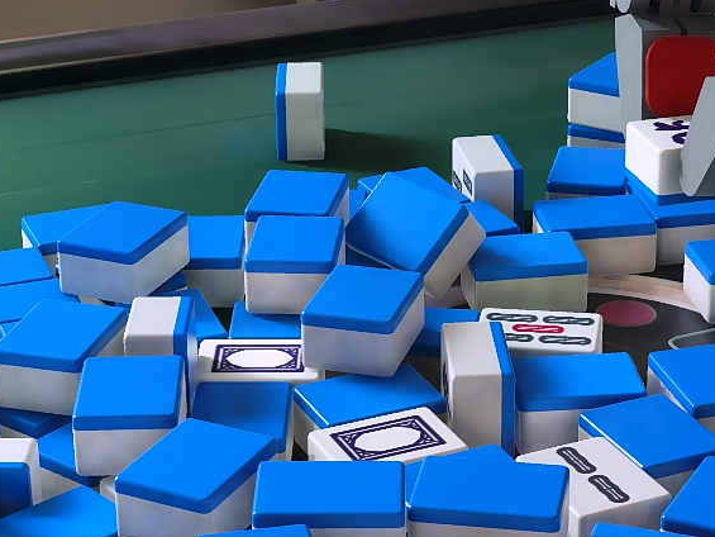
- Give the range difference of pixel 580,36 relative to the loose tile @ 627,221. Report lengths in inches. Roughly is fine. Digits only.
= 12
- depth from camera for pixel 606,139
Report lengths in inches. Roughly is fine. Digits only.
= 40
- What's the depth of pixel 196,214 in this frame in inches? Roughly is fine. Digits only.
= 39
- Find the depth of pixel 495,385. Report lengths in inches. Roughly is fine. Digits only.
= 30
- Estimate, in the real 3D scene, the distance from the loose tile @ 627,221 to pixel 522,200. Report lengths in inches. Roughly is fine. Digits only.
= 2
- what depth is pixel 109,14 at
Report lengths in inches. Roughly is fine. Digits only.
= 87
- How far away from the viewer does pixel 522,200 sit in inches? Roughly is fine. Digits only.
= 38
